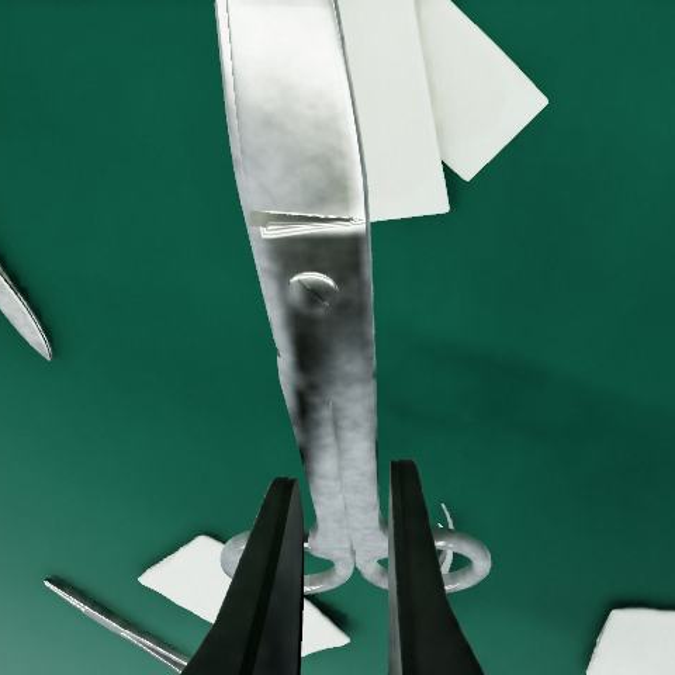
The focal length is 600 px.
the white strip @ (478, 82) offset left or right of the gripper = 2.4 cm right.
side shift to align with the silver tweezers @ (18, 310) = 9.6 cm left.
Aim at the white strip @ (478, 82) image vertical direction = Up.
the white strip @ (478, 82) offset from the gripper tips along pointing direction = 5.1 cm.
